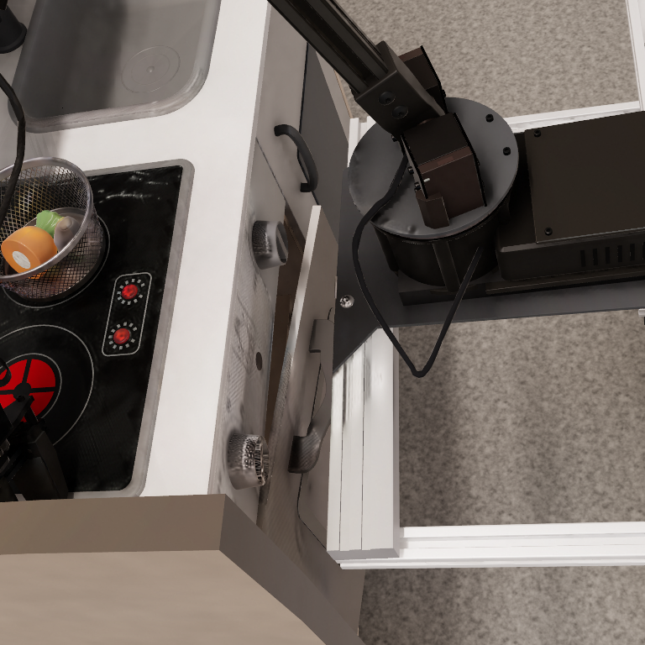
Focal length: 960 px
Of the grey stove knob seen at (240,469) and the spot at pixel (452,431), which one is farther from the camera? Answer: My answer is the spot at pixel (452,431).
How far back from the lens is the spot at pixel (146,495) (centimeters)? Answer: That's 61.3 centimetres.
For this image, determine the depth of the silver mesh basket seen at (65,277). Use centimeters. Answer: The depth is 68.5 centimetres.
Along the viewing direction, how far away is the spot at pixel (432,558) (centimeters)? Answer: 56.2 centimetres from the camera.
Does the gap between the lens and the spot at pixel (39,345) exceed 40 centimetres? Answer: Yes
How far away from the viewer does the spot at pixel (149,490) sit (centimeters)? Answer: Roughly 61.4 centimetres from the viewpoint.
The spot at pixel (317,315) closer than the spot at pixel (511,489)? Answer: Yes
